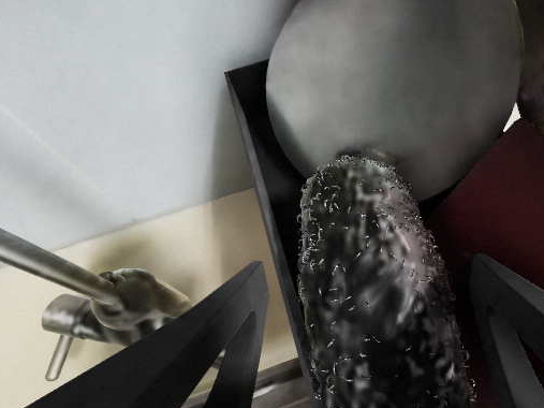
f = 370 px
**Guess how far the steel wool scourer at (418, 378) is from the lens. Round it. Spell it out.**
Four inches

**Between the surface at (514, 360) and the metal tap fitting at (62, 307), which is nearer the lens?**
The surface at (514, 360)

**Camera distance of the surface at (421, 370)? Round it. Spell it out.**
Four inches

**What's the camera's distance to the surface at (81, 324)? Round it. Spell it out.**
Eight inches

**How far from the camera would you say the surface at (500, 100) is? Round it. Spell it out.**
Five inches

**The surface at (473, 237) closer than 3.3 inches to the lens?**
No

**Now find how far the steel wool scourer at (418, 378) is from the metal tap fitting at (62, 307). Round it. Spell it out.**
Seven inches

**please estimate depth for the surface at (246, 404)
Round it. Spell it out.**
Four inches

